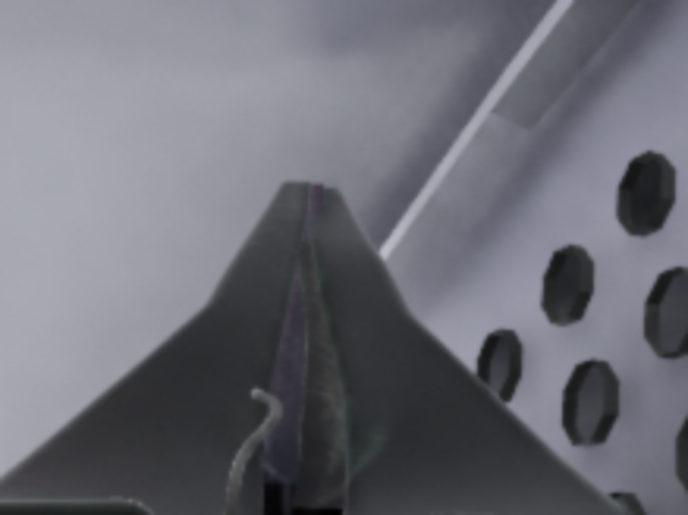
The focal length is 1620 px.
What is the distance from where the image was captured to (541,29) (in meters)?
0.153

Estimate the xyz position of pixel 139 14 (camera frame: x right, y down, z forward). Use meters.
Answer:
(-0.021, -0.025, 0.166)

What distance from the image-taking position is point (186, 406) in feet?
0.312

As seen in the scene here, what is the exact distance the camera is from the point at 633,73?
158mm

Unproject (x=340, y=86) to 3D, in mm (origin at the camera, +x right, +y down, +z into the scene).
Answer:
(0, -18, 169)

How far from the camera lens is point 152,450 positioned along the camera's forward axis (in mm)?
88

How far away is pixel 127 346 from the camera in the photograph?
0.668 feet

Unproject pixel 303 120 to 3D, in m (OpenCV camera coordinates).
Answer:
(-0.004, -0.015, 0.173)

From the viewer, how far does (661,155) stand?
148mm

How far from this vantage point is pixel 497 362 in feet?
0.643

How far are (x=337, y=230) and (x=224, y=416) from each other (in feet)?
0.132

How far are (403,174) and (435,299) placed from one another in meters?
0.018

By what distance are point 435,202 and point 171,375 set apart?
8.3cm

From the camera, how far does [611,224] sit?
0.154m

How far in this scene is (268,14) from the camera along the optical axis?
163mm
